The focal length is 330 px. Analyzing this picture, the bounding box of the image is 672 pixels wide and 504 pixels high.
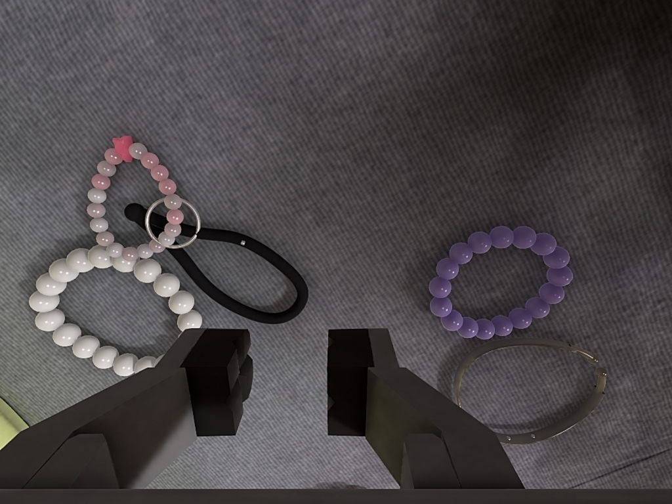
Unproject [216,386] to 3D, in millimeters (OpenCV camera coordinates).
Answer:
(-24, 27, 68)

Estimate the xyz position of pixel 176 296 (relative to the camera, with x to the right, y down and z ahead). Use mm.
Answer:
(-74, 20, 154)

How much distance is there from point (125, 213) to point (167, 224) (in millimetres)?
21

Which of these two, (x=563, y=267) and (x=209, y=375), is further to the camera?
(x=563, y=267)

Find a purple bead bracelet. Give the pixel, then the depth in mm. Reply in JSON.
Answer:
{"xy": [520, 238], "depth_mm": 139}

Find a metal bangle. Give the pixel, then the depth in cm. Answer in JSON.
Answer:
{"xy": [591, 405], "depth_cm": 17.2}

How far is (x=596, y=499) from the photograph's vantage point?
3.3 centimetres

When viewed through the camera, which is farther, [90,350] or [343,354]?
[90,350]

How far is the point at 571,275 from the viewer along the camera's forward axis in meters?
0.143

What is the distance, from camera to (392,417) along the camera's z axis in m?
0.061

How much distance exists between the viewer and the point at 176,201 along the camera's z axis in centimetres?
13.6

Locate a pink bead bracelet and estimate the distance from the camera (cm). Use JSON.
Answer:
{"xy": [168, 235], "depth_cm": 14.2}

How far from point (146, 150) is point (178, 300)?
66 millimetres

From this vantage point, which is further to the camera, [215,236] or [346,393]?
[215,236]

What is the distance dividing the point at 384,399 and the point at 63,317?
0.176 meters

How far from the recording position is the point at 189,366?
6.6cm

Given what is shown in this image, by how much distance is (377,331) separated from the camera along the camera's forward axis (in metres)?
0.078

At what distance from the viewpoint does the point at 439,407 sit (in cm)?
5.5

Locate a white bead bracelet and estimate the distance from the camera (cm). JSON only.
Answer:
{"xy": [71, 336], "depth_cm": 16.2}

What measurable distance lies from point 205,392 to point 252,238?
8.9 cm

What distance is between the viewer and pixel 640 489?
0.035 m
